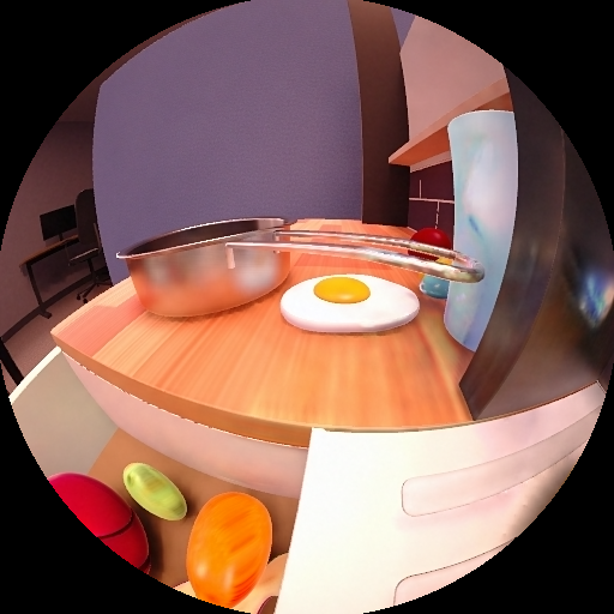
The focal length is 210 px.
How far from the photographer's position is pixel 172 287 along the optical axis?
2.59 inches

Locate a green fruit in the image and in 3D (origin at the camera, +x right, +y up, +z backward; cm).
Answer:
(163,500), at (-6.0, -8.1, -4.8)

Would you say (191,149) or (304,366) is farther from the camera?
(191,149)

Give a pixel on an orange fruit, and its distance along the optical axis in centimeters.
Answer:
(217, 528), 4.0 centimeters

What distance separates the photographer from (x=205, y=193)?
456 mm

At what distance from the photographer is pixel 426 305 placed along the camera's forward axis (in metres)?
0.080

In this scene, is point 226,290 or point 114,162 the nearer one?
point 226,290

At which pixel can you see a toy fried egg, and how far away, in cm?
(354, 305), 7.1 cm

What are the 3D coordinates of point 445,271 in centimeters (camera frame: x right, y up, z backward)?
(2.2, 0.6, -2.9)

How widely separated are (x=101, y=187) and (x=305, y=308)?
38.86 inches

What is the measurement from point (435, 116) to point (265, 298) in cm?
27.4

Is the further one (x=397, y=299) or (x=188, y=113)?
(x=188, y=113)

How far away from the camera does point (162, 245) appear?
0.367 feet

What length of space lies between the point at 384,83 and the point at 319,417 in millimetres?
433

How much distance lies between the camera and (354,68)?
0.258m

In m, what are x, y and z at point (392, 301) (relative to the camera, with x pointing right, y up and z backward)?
(0.031, 0.002, -0.072)

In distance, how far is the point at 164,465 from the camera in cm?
8.6

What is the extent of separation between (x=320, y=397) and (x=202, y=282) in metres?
0.054

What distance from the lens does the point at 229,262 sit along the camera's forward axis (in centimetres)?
6.7

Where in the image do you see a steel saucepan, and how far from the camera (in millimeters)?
(161, 264), 61 millimeters

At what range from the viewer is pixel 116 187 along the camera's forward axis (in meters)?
0.456
